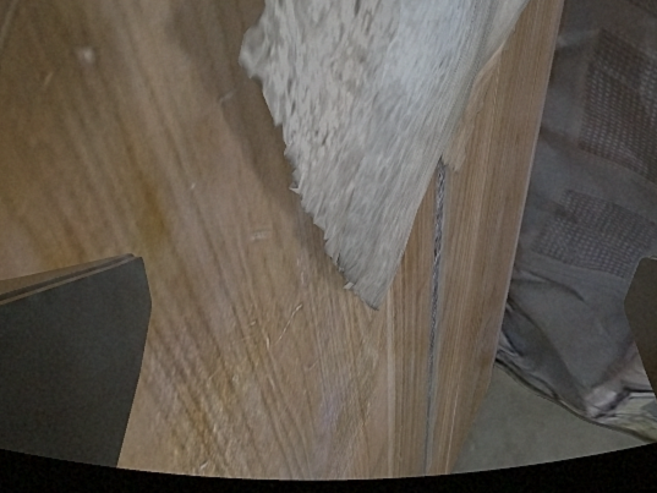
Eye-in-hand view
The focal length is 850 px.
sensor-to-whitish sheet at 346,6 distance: 10 inches
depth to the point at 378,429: 24 inches
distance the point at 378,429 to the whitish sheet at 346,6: 17 inches
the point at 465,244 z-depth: 27 inches
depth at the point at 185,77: 9 inches
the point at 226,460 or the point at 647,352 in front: The point at 647,352
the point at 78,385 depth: 4 inches
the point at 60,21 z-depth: 7 inches
